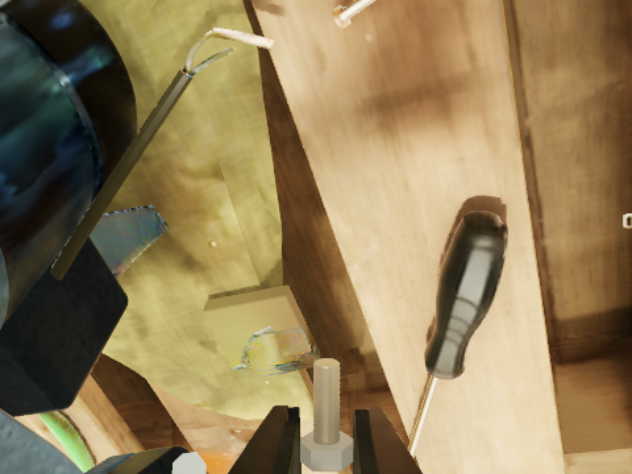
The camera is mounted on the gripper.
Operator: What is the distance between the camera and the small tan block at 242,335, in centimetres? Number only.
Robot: 32.6
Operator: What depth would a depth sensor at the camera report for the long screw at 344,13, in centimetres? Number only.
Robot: 23.0
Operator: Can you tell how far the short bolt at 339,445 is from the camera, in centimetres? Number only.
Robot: 10.8
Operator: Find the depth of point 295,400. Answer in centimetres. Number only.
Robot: 37.2
